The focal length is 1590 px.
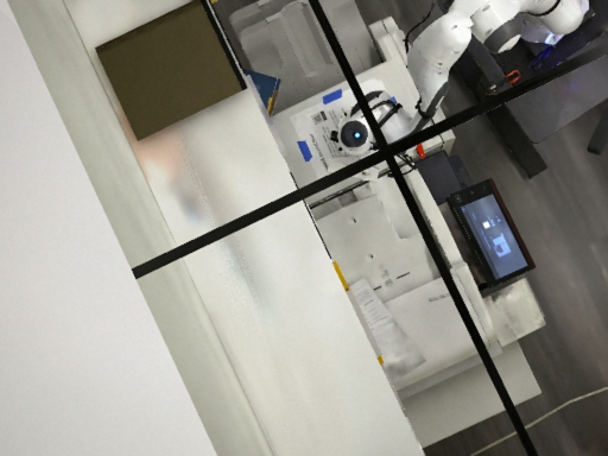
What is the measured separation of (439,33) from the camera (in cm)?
380.1

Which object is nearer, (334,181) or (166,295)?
(334,181)

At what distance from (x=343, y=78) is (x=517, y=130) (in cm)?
99.5

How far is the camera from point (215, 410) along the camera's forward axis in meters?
2.992

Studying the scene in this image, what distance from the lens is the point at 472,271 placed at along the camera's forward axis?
4463 mm

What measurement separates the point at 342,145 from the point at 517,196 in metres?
1.577

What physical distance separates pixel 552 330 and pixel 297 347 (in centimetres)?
196.3

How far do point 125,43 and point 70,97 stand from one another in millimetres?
692

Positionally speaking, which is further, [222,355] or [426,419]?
[426,419]

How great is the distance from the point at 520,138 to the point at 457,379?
1176mm

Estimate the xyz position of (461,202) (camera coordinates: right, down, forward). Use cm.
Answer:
(43.9, -7.1, 443.2)

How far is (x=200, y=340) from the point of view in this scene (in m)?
3.273

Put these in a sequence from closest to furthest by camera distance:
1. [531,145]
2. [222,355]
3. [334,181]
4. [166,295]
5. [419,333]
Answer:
[334,181], [166,295], [222,355], [419,333], [531,145]

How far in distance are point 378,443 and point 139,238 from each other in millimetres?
873

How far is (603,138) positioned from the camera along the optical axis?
12.580ft

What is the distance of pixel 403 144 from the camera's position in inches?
108.49

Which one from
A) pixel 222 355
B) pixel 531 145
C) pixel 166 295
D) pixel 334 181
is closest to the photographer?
pixel 334 181

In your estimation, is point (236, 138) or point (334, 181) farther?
point (236, 138)

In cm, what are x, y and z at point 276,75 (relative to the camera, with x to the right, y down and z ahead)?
(-8.0, -44.0, 458.1)

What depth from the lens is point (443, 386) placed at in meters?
4.520

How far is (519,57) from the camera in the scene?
14.670 feet

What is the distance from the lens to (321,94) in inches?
177.94

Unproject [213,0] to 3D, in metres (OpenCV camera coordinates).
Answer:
(-0.237, -0.592, 4.141)
